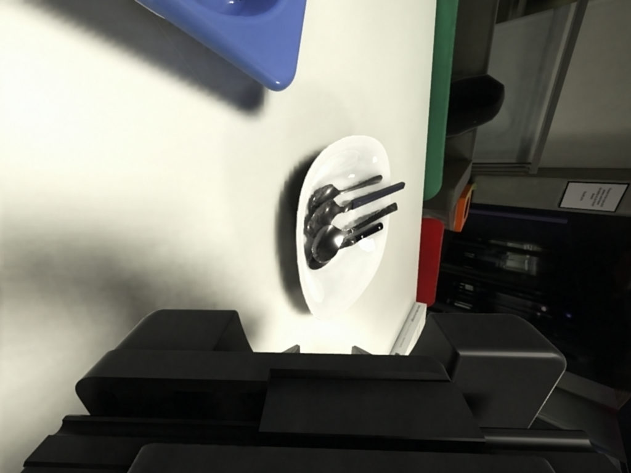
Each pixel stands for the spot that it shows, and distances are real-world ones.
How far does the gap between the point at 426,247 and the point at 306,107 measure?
0.837 metres

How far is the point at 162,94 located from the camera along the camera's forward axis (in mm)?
142

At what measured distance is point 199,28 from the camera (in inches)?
4.36

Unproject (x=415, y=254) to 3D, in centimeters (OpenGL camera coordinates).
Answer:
(30.3, -5.5, -71.6)

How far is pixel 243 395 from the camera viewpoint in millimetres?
40

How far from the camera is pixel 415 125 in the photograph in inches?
19.66

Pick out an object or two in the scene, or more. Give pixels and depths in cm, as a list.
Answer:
- spoon [331,244]: 29.7 cm
- cutlery [331,209]: 29.0 cm
- steel teaspoon [328,189]: 27.7 cm

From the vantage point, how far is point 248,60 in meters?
0.131

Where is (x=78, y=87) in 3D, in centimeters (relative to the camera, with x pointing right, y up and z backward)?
(-11.5, 7.2, -11.5)

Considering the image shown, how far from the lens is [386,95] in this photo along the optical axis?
370 millimetres

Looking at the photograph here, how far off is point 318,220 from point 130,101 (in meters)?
0.190

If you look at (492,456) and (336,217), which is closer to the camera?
(492,456)

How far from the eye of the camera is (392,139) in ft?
1.384

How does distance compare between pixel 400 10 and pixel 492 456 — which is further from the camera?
pixel 400 10

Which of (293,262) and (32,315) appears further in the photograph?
(293,262)

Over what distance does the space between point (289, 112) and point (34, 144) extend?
0.171 metres

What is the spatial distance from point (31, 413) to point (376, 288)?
1.540 feet

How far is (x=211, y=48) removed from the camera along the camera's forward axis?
120mm
